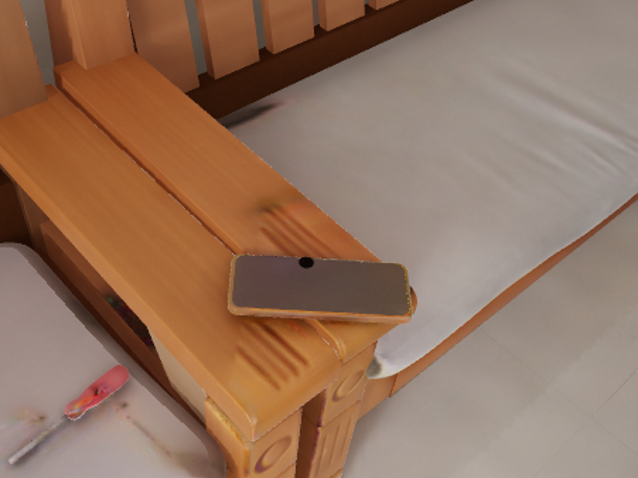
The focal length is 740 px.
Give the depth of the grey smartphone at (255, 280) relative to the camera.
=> Roughly 76.0 cm.
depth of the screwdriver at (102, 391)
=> It's about 84.0 cm away.
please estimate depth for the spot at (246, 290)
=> 75.0 cm or so.
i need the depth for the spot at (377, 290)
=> I'd estimate 76.7 cm.
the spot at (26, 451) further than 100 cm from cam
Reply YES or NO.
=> NO
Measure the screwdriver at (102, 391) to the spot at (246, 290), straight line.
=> It's about 23.0 cm.
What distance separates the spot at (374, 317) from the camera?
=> 74.4 cm.
